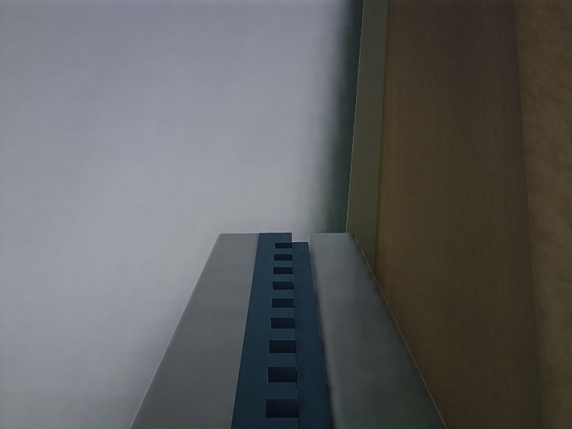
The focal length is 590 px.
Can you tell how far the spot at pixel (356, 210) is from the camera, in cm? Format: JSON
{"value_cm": 9.2}
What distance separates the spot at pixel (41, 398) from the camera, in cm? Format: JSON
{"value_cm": 10.1}
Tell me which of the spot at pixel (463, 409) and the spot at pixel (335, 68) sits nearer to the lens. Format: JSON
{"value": "spot at pixel (463, 409)"}
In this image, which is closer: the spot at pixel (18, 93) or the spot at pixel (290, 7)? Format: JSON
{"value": "spot at pixel (18, 93)"}
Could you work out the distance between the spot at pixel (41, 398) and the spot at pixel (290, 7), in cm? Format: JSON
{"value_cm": 9.8}
